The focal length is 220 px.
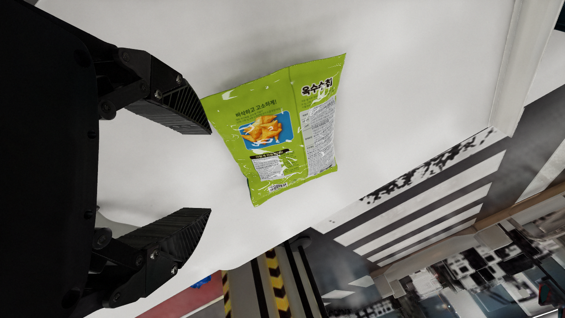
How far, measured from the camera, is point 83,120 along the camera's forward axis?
0.217 feet

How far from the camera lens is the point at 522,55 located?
332mm

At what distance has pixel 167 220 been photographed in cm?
15.6

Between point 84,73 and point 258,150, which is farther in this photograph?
point 258,150

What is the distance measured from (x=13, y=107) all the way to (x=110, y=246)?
0.062 meters

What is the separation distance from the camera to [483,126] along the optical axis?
0.493 m

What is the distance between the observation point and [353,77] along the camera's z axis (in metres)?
0.300

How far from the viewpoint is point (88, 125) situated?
0.068 metres

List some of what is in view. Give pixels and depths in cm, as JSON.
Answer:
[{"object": "white divider strip", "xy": [527, 51], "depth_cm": 32.3}]

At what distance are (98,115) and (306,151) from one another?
0.253 metres

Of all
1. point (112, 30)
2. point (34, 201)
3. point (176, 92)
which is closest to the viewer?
point (34, 201)

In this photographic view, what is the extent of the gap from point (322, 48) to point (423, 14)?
0.130 m

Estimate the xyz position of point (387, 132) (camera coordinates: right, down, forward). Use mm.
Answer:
(195, -50, 408)

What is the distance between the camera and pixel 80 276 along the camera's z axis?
0.215ft

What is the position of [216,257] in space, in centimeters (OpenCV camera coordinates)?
(-17.4, 26.2, 58.5)

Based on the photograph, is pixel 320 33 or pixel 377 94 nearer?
pixel 320 33

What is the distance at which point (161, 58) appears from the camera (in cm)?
21.9
